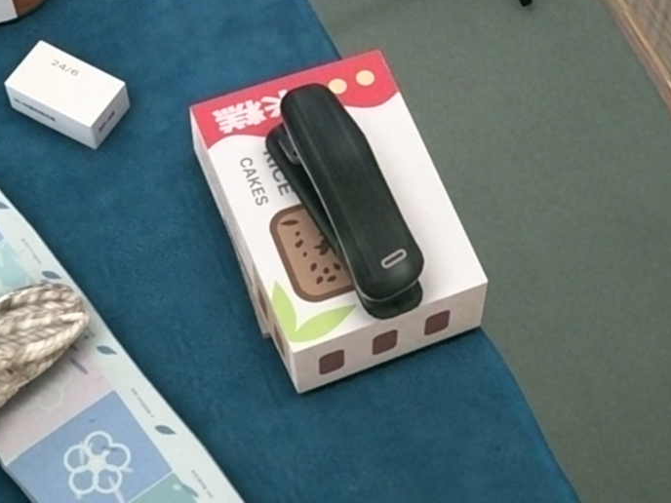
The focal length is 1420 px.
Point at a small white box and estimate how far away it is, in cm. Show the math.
Pixel: (80, 96)
Edge pixels: (16, 69), (118, 120)
Apparent size = √((118 − 16)² + (120 − 69)²) = 114 px
Physical size ≈ 6.8 cm
Distance = focal length × physical size ÷ apparent size = 1420 × 6.8 ÷ 114 = 84.7 cm
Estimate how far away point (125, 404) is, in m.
0.732
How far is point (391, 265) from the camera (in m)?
0.697
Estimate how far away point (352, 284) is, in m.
0.723
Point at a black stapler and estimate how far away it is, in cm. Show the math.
Pixel: (328, 147)
Edge pixels: (285, 93), (416, 307)
Apparent size = √((416 − 285)² + (307 − 93)²) = 251 px
Physical size ≈ 12.9 cm
Distance = focal length × physical size ÷ apparent size = 1420 × 12.9 ÷ 251 = 73.0 cm
